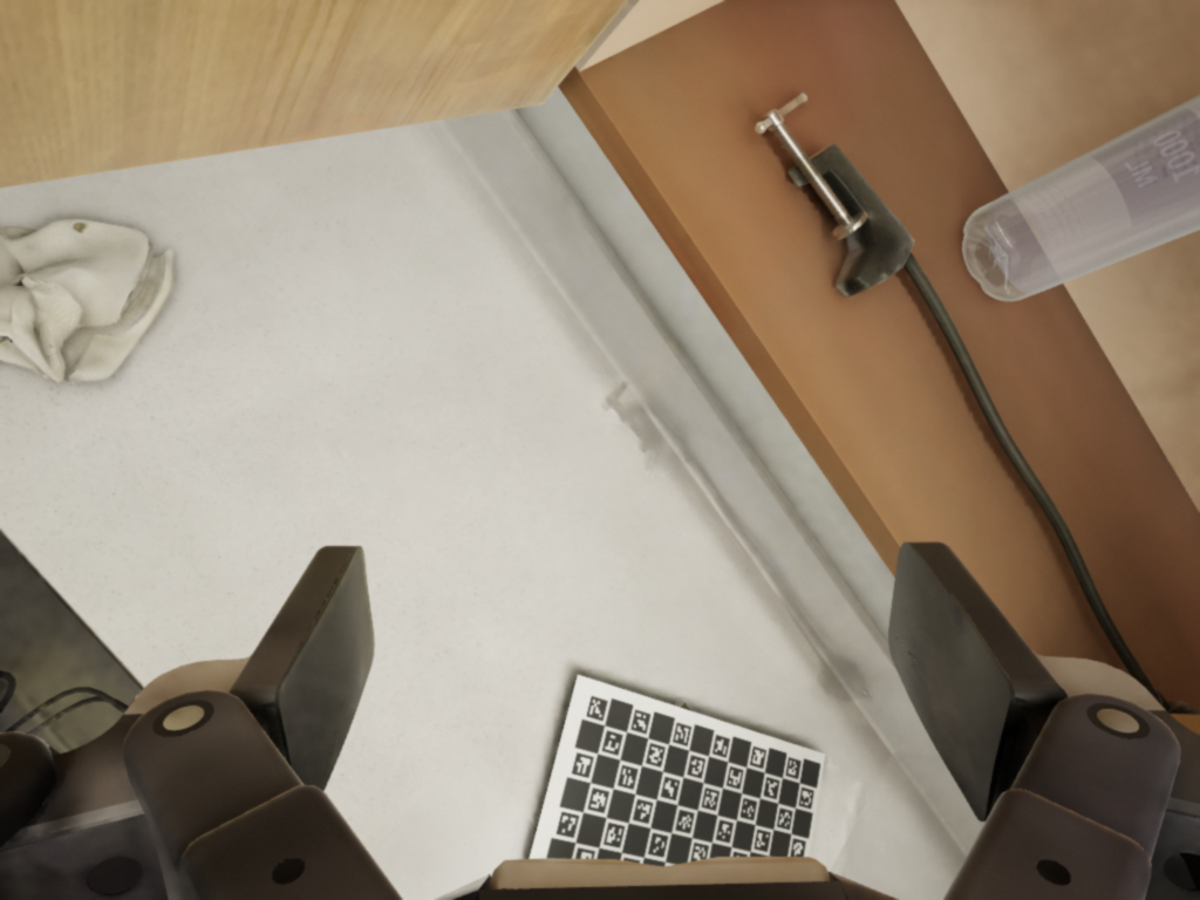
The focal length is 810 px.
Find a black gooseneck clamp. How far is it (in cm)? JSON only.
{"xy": [867, 250], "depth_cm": 48.1}
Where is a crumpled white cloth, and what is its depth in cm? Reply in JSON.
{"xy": [46, 308], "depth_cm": 67.4}
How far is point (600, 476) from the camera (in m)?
0.990
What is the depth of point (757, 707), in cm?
104.0
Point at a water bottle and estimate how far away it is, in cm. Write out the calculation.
Location: (1023, 243)
Edge pixels: (1072, 160), (1123, 259)
Apparent size = √((1123 − 1072)² + (259 − 160)²) = 111 px
Actual size ≈ 7.1 cm
Depth = focal length × actual size / apparent size = 810 × 7.1 / 111 = 51.8 cm
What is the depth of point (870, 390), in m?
0.485
